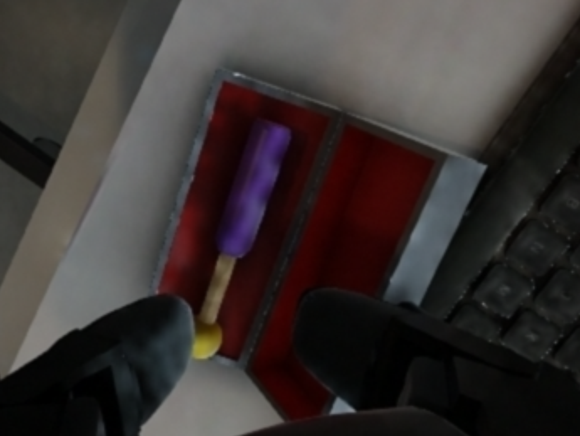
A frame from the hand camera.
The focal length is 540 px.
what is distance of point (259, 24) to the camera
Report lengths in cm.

approximately 19.0 cm

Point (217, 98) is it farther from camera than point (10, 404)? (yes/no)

yes

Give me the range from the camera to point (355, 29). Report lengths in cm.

approximately 19.1 cm

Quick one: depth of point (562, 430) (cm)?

approximately 7.8 cm

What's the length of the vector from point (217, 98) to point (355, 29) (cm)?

approximately 5.4 cm

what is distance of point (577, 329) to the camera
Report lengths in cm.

approximately 20.6 cm

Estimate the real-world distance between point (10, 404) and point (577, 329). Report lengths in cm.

approximately 19.3 cm

